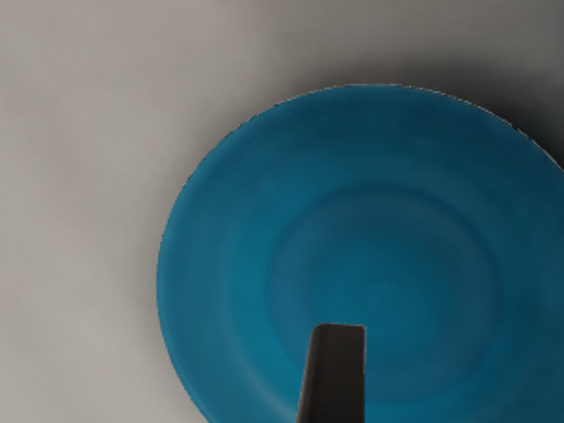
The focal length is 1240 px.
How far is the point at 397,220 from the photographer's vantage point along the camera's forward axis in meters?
0.266

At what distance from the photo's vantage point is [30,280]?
293 millimetres

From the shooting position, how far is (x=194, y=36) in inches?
10.45

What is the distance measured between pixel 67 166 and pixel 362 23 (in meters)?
0.074

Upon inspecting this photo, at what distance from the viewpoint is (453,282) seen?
0.268 m

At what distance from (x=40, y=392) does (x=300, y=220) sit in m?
0.081

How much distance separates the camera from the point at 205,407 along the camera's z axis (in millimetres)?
283

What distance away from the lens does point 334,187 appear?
26.6 centimetres

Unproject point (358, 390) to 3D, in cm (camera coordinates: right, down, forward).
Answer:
(0.9, 2.0, 14.2)

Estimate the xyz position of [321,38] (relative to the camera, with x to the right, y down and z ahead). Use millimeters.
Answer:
(8, -36, 260)

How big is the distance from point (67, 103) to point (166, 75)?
24mm

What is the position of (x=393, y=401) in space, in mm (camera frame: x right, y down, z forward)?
(25, 43, 281)

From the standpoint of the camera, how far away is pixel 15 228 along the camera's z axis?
289 millimetres

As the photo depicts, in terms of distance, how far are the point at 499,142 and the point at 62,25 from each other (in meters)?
0.097

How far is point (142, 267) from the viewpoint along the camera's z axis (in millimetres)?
286

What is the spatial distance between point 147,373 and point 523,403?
88 millimetres

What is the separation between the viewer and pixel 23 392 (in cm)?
30.3

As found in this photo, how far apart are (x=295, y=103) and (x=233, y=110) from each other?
0.019 m
